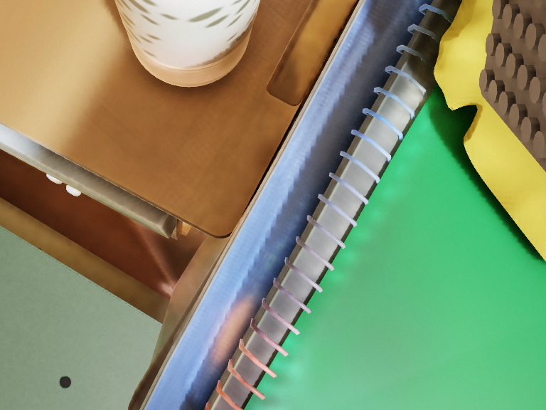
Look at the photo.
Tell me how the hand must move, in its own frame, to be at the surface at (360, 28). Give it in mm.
right 47, then down 33, then forward 91
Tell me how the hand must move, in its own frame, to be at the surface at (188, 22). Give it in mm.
right 0, then down 30, then forward 85
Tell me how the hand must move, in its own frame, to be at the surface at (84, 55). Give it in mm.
left 41, then down 72, then forward 177
